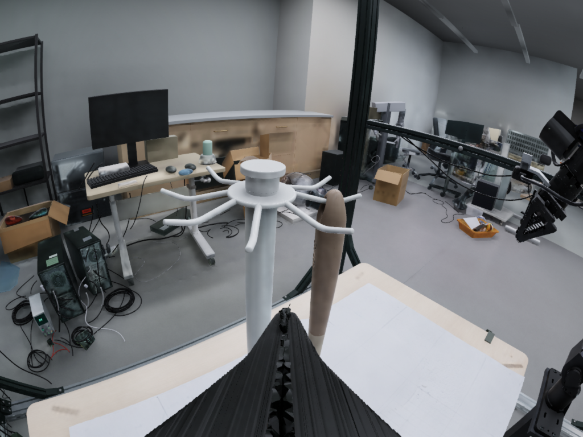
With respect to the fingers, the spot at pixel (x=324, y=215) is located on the right.
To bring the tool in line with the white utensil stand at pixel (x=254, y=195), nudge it left.
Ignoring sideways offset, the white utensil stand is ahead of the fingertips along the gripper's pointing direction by 0.070 meters.
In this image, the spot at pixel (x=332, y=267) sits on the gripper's right.
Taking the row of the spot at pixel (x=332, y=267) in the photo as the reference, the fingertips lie below it.
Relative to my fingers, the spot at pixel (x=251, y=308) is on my left.
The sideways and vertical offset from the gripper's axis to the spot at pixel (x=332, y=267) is 0.026 meters right and 0.024 meters down.
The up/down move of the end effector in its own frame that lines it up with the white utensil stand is 0.024 meters up.
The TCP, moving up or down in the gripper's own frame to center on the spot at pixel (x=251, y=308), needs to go 0.059 meters down.
